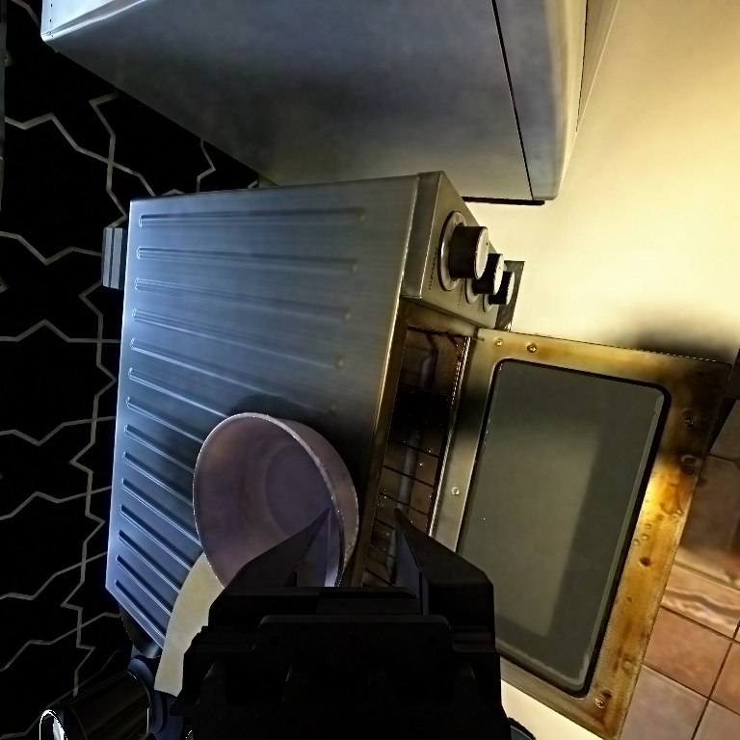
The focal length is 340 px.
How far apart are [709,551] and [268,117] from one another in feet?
4.966

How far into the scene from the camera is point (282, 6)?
18.9 centimetres

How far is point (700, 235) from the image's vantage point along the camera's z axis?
310 millimetres

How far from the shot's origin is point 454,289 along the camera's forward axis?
0.742ft

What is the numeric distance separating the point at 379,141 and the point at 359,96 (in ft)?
0.199

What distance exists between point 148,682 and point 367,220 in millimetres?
690

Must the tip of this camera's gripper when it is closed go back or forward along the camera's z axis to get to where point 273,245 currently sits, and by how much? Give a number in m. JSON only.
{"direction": "forward", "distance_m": 0.049}

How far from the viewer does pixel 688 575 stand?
3.385 feet

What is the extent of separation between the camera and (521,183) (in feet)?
1.065

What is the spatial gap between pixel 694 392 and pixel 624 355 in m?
0.054

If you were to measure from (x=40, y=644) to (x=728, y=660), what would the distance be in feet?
5.453

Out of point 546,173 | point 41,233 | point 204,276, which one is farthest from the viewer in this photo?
point 41,233

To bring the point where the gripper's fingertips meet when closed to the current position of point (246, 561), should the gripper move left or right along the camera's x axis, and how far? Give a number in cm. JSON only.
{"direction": "left", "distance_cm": 7.5}

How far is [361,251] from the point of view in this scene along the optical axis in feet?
0.642

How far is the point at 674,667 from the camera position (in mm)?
1056

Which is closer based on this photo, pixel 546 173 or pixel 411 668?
pixel 411 668

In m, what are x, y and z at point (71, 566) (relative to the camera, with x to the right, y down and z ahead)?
(-0.416, 0.274, 0.473)

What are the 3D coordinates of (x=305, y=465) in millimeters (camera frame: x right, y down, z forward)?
(-41, 61, 216)

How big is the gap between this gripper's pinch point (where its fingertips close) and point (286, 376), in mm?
103

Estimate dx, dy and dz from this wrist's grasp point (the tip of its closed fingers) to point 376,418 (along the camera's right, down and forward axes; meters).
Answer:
(0.008, -0.052, 0.014)

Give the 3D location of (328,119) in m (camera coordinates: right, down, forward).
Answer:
(-0.037, -0.219, 0.297)

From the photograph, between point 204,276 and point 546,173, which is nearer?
point 204,276

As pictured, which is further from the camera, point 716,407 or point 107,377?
point 107,377

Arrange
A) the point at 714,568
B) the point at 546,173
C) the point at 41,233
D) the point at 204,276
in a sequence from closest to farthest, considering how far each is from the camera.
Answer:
the point at 204,276
the point at 546,173
the point at 41,233
the point at 714,568

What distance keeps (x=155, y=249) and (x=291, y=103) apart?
171 millimetres

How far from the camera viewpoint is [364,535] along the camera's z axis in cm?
21.1

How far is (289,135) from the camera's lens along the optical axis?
1.131 feet
